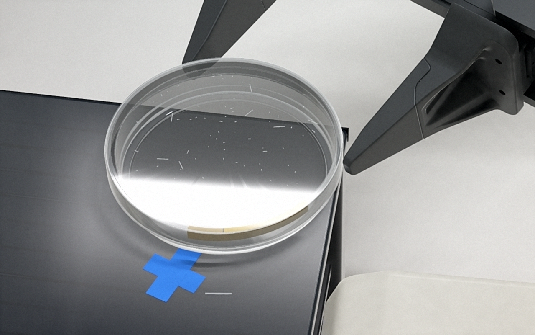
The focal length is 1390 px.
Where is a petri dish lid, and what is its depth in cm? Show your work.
Pixel: (212, 145)
Endpoints: (104, 153), (343, 153)
Apparent size = 343 - 104 = 239 px
True size ~ 9.2 cm
Depth = focal length * true size / apparent size = 1390 * 9.2 / 239 = 53.5 cm
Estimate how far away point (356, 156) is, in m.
0.53
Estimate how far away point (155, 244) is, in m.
0.53
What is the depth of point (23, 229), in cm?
54.0
